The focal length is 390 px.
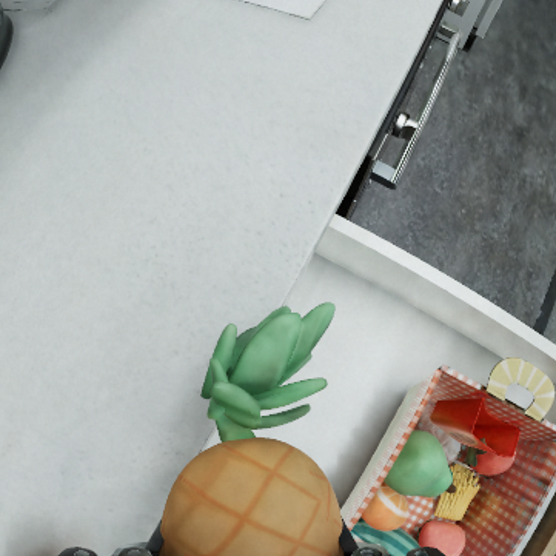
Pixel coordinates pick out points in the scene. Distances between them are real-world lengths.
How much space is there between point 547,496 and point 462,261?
97.9 cm

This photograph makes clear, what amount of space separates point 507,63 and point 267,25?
1.636m

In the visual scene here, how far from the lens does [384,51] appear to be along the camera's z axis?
1.013 ft

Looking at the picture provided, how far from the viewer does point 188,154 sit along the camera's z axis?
28.5cm

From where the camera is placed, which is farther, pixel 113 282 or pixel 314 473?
pixel 113 282

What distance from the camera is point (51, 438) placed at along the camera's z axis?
0.787ft

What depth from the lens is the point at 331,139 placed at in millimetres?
287

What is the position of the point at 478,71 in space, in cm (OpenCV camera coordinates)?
(84.0, -86.7, 134.7)

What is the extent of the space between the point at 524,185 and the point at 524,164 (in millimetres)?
97

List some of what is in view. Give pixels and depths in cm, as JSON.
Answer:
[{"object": "red container", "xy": [468, 413], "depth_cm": 30.9}, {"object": "pineapple plushie", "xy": [284, 516], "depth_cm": 11.8}]

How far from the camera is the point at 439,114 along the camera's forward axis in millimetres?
1291

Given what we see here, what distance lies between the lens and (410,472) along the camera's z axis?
31.8cm

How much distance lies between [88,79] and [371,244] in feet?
0.992

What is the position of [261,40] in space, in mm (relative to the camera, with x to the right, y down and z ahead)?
(-12, -214, 311)

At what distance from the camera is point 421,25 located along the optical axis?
1.045ft

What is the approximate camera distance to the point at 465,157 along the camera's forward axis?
1253mm

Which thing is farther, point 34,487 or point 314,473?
point 34,487

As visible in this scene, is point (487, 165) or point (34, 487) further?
point (487, 165)
